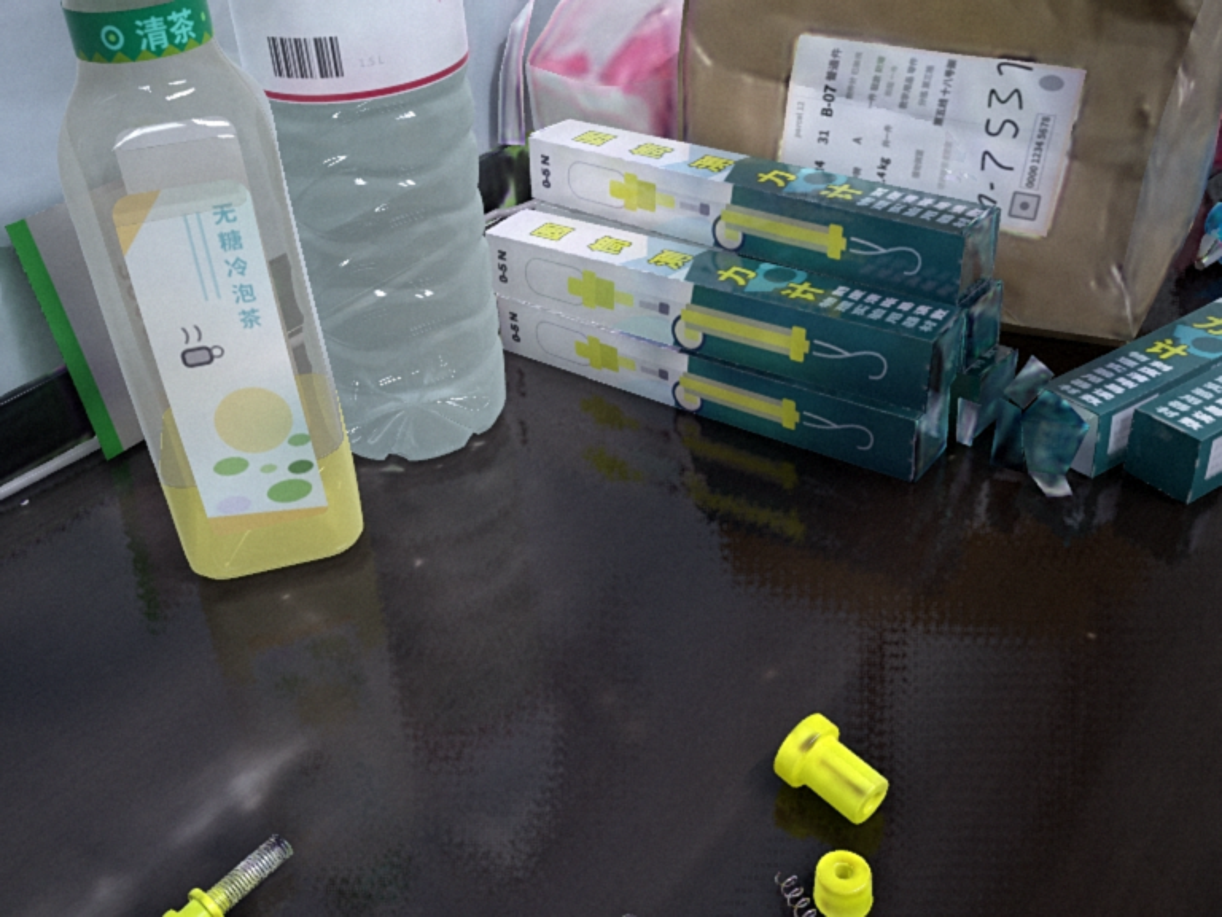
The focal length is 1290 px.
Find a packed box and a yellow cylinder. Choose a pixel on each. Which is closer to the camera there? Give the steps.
Packed box: at (794, 308), depth ≈ 52.1 cm
Yellow cylinder: at (852, 892), depth ≈ 34.7 cm
Depths: 34.7 < 52.1
Closer: yellow cylinder
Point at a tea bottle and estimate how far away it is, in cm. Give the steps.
Location: (124, 142)
Edge pixels: (98, 301), (302, 253)
Apparent span = √((302 - 98)² + (301 - 253)²) = 210 px
Physical span ≈ 6.8 cm
Depth = focal length × physical span / apparent span = 1290 × 6.8 / 210 = 41.8 cm
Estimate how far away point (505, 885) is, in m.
0.371
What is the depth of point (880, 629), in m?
0.450
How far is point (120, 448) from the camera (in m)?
0.574
